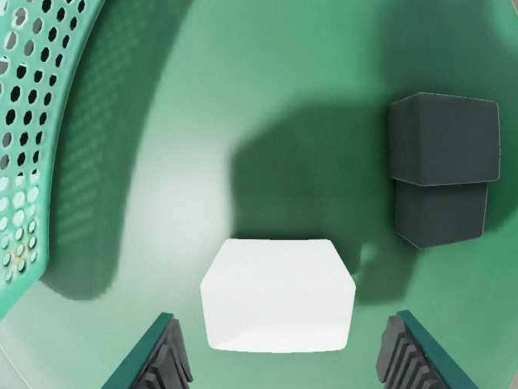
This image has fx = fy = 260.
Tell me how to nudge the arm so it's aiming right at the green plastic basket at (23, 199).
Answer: left 13.3 centimeters; up 3.8 centimeters
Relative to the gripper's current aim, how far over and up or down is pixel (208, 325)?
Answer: left 2.6 centimeters; up 0.2 centimeters
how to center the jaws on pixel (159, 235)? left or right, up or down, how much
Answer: left 6.2 centimeters; up 1.8 centimeters
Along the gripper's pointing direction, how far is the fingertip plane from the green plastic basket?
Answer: around 2.5 centimeters
